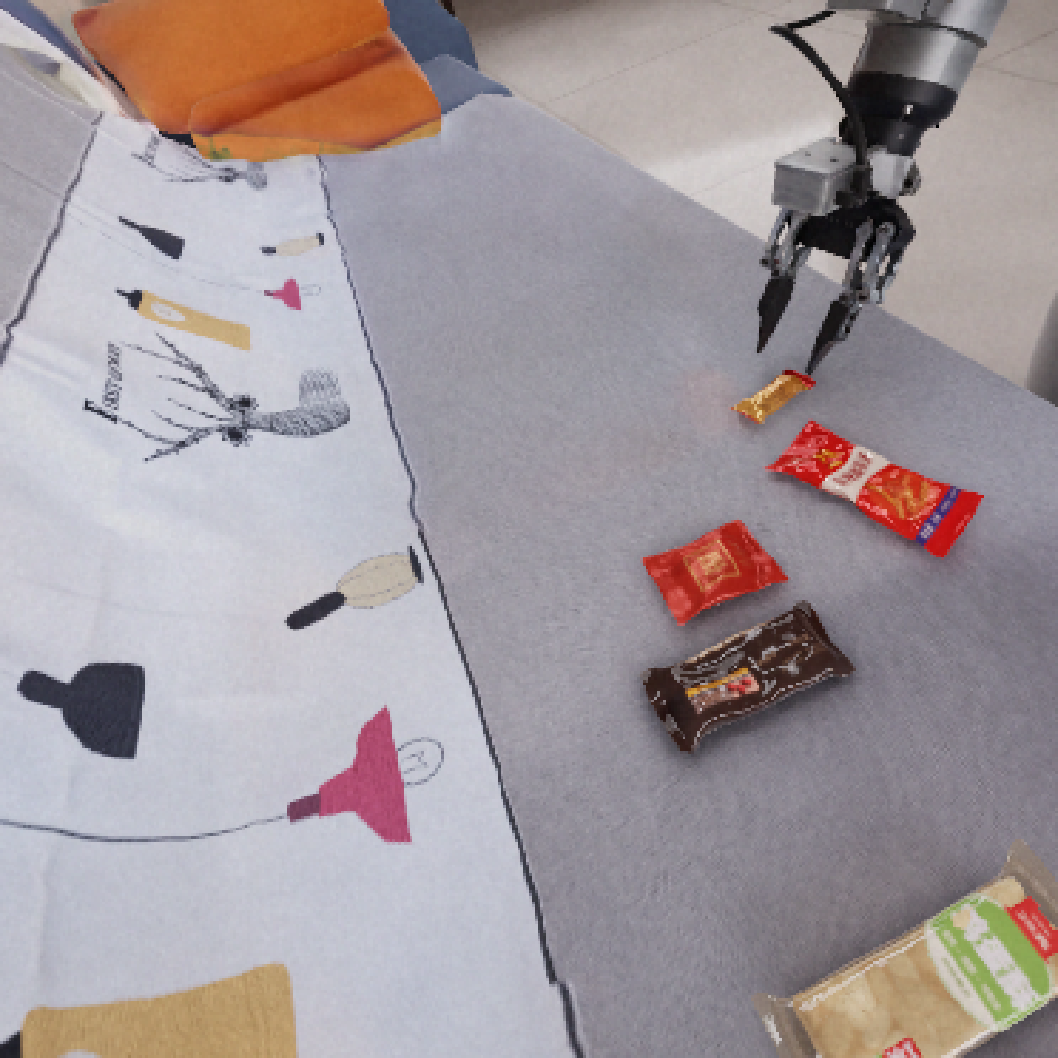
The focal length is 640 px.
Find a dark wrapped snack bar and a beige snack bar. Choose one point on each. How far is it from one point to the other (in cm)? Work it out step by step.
Dark wrapped snack bar: pixel (803, 661), depth ≈ 36.8 cm
Beige snack bar: pixel (829, 1030), depth ≈ 25.8 cm
Gap in the image plane ≈ 11.8 cm
Depth gap = 36.8 − 25.8 = 11.0 cm
Distance = √(gap in the image plane² + depth gap²) = √(11.8² + 11.0²) = 16.1 cm
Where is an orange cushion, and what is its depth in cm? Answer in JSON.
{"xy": [197, 58], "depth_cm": 105.1}
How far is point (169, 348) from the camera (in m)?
0.64
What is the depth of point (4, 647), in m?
0.33
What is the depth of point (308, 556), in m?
0.51
